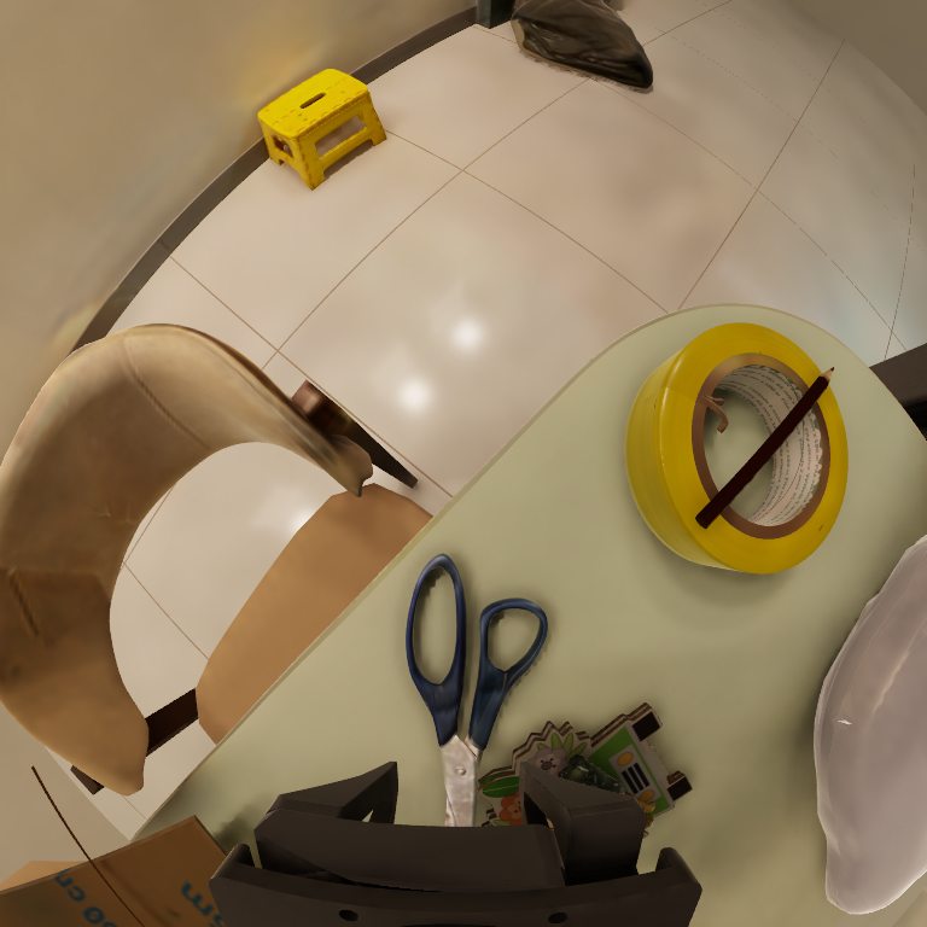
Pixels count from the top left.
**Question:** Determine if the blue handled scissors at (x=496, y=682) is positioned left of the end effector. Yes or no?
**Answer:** No.

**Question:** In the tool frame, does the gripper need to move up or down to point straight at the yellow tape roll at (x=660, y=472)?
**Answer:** Up.

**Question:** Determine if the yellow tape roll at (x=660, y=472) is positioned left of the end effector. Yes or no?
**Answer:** No.

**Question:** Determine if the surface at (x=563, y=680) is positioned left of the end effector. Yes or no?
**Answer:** No.

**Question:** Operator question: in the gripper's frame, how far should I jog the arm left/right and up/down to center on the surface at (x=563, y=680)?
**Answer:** 51 millimeters right and 24 millimeters up.

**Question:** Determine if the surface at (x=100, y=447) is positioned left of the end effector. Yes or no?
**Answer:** Yes.

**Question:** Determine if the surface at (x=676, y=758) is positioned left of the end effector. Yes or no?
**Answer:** No.

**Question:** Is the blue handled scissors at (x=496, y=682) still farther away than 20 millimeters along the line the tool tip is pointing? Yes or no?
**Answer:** Yes.

